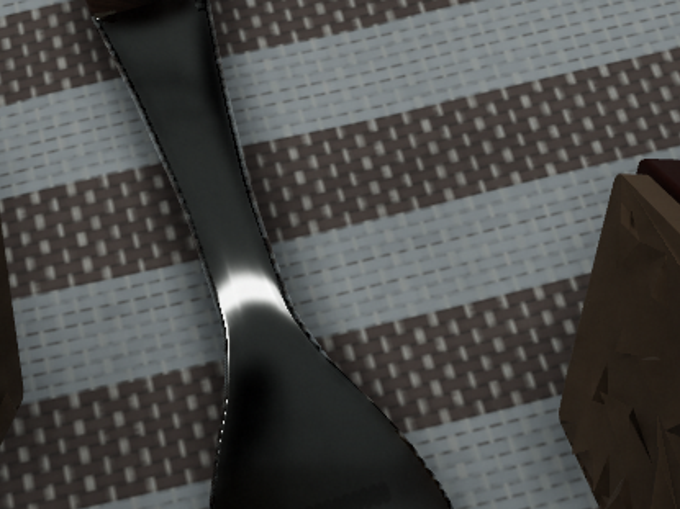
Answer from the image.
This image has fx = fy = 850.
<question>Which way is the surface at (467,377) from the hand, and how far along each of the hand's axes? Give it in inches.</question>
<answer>Right 0.7 inches; down 0.6 inches; forward 0.4 inches.</answer>
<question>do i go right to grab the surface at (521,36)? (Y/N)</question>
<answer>Y.</answer>
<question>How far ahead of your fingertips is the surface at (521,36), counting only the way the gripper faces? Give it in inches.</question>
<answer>1.5 inches.</answer>
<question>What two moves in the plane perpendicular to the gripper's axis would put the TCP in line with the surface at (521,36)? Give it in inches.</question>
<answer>Right 1.0 inches; up 0.5 inches.</answer>
